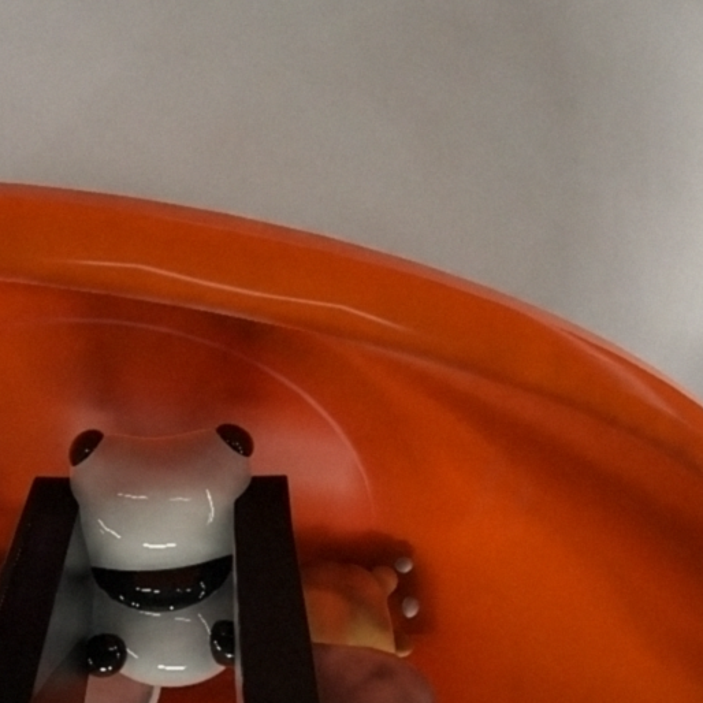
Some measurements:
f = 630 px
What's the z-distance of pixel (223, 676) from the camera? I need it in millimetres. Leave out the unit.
137
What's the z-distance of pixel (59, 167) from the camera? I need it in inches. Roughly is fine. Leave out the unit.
3
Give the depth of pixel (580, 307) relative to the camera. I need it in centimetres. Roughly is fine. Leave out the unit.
11
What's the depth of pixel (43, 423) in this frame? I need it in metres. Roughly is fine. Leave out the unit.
0.09
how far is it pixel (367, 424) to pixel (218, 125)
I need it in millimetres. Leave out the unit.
53
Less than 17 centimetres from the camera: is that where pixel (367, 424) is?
yes
